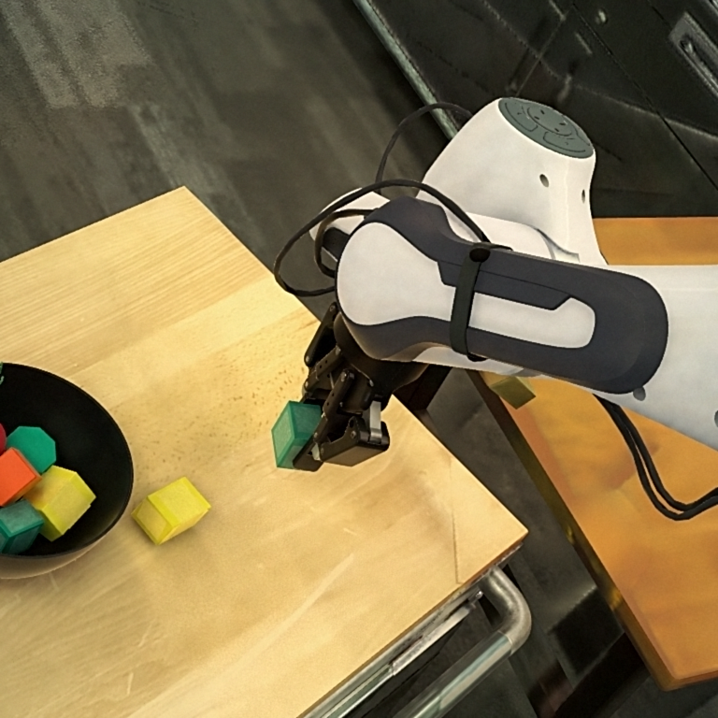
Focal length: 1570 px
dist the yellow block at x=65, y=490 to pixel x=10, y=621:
0.099 m.
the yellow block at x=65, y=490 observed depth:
1.130 m.
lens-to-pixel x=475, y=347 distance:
0.870 m.
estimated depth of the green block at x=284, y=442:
1.208 m.
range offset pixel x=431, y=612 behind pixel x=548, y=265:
0.428 m.
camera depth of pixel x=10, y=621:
1.100 m.
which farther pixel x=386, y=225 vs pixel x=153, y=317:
Pixel x=153, y=317.
